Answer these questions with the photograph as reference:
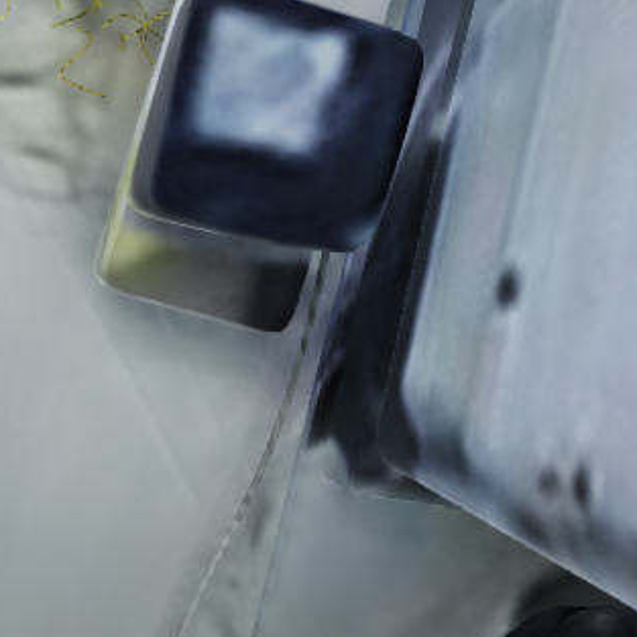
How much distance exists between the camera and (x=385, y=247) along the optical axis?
0.304 m

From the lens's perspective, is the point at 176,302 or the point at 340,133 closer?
the point at 340,133

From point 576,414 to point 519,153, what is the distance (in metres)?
0.075

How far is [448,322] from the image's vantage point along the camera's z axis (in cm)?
25.6

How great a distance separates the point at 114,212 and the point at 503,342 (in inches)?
4.64

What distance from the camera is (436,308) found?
10.41 inches

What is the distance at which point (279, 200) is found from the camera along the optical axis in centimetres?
22.5

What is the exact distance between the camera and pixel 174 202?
0.217 m

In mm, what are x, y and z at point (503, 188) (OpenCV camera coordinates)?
(48, -34, 243)

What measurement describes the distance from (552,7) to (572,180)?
0.054 m

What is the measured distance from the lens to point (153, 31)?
283 millimetres

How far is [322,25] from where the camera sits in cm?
22.4

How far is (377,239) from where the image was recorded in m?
0.312

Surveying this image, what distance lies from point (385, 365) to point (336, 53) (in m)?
0.106

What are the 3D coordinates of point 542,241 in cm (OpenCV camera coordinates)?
(5.3, -1.9, 22.2)
